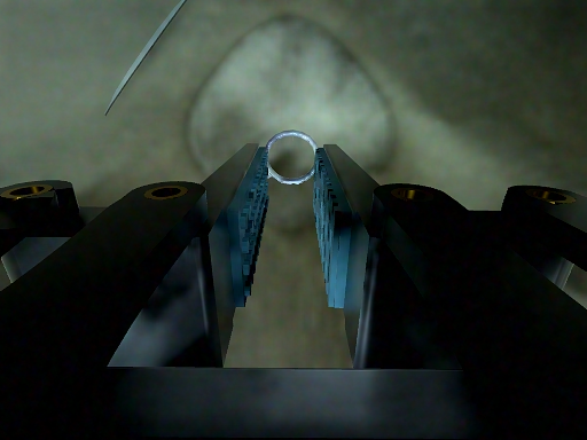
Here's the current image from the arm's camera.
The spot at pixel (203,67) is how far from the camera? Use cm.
13.9cm
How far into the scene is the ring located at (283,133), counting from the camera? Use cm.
10.5cm
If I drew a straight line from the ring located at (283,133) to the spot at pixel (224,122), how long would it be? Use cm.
7.8cm
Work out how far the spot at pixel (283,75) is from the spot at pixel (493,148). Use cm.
11.2cm
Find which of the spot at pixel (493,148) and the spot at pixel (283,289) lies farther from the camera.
the spot at pixel (283,289)
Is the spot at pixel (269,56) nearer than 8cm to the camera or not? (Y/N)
N
